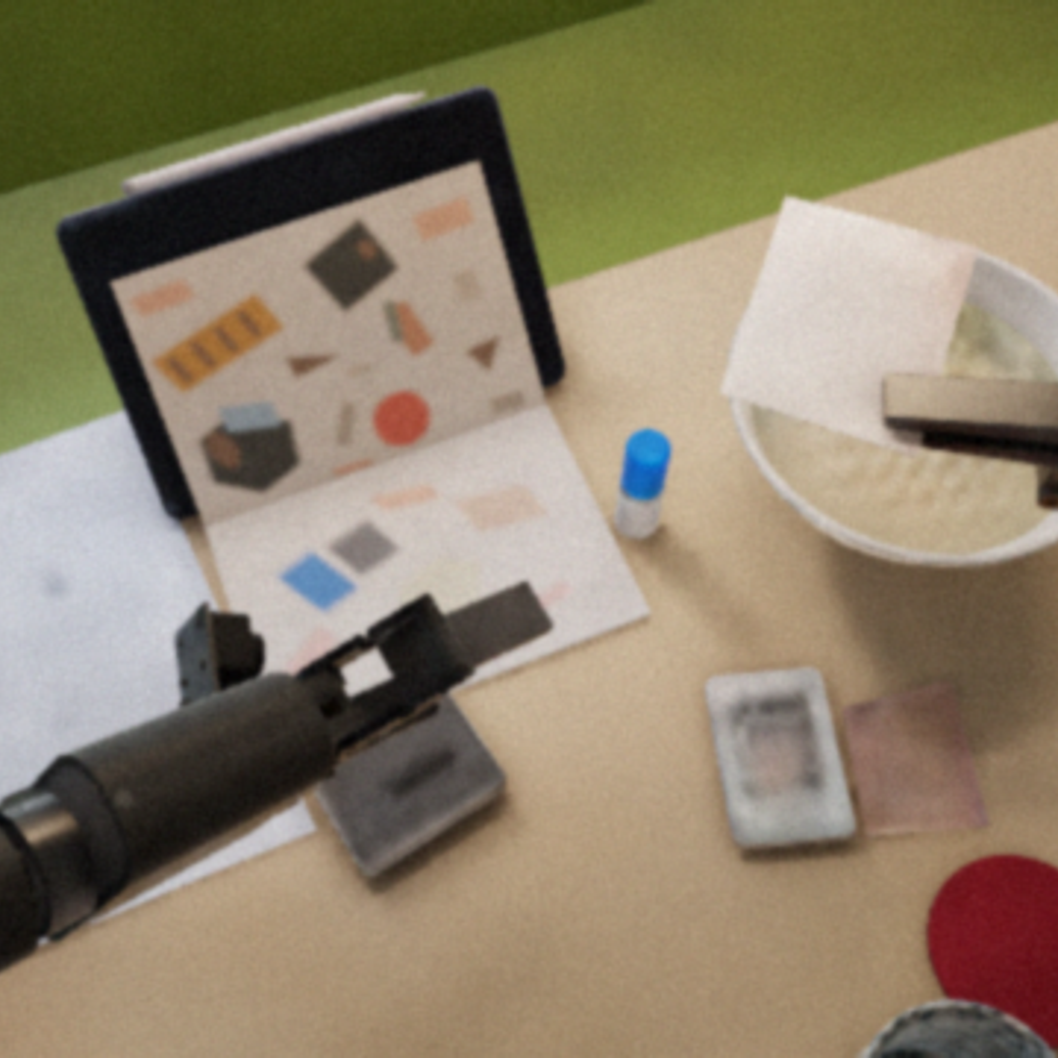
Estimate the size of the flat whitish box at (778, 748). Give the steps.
True size ~ 9.1 cm
Endpoints: (764, 673), (796, 843)
Size in pixels = sqrt((796 - 764)**2 + (843 - 673)**2) = 173 px
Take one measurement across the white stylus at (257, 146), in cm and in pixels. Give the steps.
True size ~ 17.2 cm
Endpoints: (123, 189), (425, 94)
Size in pixels = sqrt((425 - 123)**2 + (189 - 94)**2) = 317 px
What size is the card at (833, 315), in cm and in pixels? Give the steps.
True size ~ 7.7 cm
Endpoints: (755, 289), (945, 352)
Size in pixels = sqrt((945 - 755)**2 + (352 - 289)**2) = 200 px
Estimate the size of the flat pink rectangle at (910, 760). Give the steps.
True size ~ 7.4 cm
Endpoints: (893, 693), (928, 831)
Size in pixels = sqrt((928 - 893)**2 + (831 - 693)**2) = 142 px
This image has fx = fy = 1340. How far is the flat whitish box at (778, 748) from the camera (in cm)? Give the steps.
Distance from the camera = focal length * true size / size in pixels = 1340 * 9.1 / 173 = 70.5 cm
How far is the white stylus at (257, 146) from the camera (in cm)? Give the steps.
Distance from the camera = focal length * true size / size in pixels = 1340 * 17.2 / 317 = 72.7 cm
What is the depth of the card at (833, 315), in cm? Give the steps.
Distance from the camera = focal length * true size / size in pixels = 1340 * 7.7 / 200 = 51.6 cm
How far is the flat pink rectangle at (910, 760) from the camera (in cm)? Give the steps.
Distance from the camera = focal length * true size / size in pixels = 1340 * 7.4 / 142 = 69.8 cm
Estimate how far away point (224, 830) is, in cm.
40.8
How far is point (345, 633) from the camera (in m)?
0.737
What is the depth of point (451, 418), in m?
0.793
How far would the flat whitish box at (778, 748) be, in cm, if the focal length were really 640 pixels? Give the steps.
Distance from the camera = focal length * true size / size in pixels = 640 * 9.1 / 173 = 33.7 cm
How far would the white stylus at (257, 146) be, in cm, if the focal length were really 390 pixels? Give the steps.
Distance from the camera = focal length * true size / size in pixels = 390 * 17.2 / 317 = 21.2 cm
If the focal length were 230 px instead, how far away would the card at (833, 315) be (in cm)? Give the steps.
Distance from the camera = focal length * true size / size in pixels = 230 * 7.7 / 200 = 8.9 cm
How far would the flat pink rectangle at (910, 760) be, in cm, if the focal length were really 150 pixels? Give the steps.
Distance from the camera = focal length * true size / size in pixels = 150 * 7.4 / 142 = 7.8 cm
